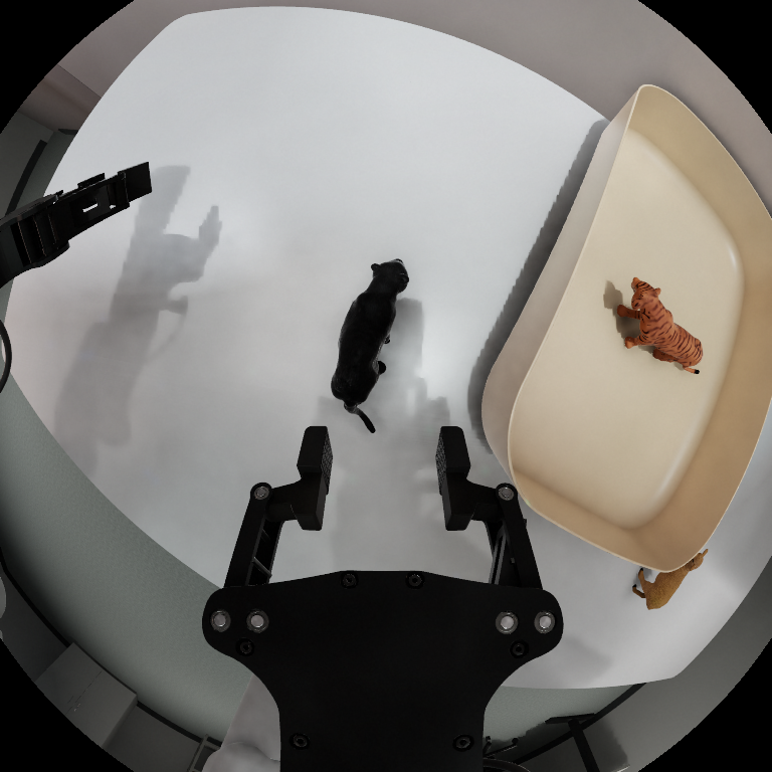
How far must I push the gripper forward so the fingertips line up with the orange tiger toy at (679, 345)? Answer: Around 6.4 cm to go.
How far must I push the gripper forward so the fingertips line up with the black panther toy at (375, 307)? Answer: Around 8.0 cm to go.
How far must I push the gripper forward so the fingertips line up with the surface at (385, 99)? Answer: Around 22.5 cm to go.
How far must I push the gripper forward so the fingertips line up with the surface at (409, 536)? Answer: Around 2.7 cm to go.
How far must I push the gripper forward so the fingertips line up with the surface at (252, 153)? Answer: Around 20.1 cm to go.
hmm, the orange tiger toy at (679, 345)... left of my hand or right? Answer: From what I can see, right.
